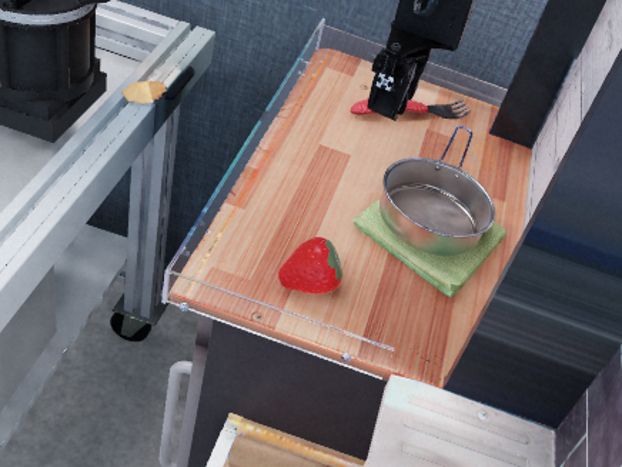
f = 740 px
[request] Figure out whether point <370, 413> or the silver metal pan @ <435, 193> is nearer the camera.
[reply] Point <370, 413>.
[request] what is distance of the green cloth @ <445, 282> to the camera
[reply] 566 millimeters.
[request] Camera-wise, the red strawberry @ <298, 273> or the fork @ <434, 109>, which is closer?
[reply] The red strawberry.
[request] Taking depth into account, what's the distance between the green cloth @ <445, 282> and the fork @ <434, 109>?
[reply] 253 millimeters.
